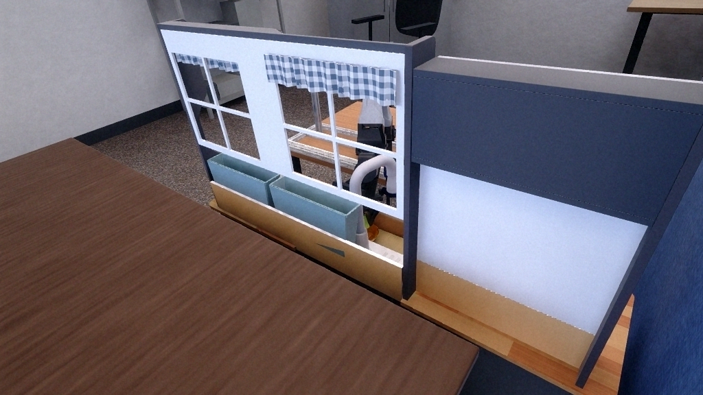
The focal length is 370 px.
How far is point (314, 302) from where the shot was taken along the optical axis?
63.1cm

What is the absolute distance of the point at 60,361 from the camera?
573 millimetres

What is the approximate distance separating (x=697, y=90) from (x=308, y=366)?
57.3 cm

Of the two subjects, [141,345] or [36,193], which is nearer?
[141,345]

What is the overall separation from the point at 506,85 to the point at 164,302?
25.37 inches

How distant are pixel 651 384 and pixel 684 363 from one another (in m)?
0.136

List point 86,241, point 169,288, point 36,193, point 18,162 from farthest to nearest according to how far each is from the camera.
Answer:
point 18,162, point 36,193, point 86,241, point 169,288

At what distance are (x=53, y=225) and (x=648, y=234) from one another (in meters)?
1.144

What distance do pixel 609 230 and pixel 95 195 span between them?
1.126 metres

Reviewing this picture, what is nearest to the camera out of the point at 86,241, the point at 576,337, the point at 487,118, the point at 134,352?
the point at 487,118

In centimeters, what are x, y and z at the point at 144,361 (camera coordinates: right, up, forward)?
(-31.2, -24.8, 56.1)

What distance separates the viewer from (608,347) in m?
0.682

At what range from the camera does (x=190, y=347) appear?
57.6 cm

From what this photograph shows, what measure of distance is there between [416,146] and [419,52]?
140 mm

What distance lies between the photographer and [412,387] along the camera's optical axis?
0.500 m

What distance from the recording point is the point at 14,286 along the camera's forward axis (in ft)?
2.345

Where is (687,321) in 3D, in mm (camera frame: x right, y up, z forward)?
(476, -176, 527)

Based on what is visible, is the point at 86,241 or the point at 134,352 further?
the point at 86,241

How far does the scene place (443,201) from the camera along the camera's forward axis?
25.69 inches

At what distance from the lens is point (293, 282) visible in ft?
2.204

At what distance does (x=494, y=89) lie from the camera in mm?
472

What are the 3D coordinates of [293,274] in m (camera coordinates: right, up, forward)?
(-0.107, -0.143, 0.689)
